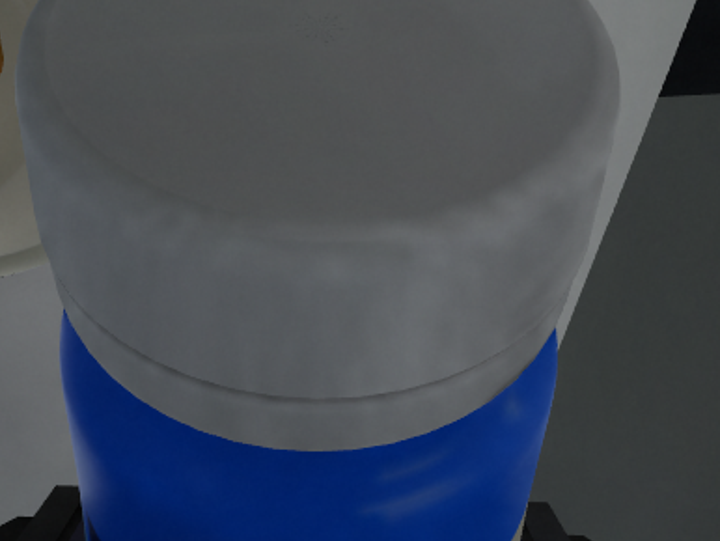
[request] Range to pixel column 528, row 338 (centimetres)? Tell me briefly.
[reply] Maybe 6.8 cm.
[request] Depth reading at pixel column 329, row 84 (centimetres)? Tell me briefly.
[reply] Maybe 6.2 cm.
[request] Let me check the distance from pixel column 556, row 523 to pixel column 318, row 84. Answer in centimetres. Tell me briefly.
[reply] I get 9.5 cm.
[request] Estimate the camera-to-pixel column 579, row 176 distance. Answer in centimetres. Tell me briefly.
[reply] I'd estimate 6.0 cm.
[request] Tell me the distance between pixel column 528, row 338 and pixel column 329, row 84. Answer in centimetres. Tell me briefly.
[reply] That's roughly 2.2 cm.
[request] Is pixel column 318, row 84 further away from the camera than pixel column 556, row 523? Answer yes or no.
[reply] No
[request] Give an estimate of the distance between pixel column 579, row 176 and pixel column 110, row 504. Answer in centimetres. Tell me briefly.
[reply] roughly 4.8 cm
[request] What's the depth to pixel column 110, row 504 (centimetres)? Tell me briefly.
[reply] It's 8.2 cm away.
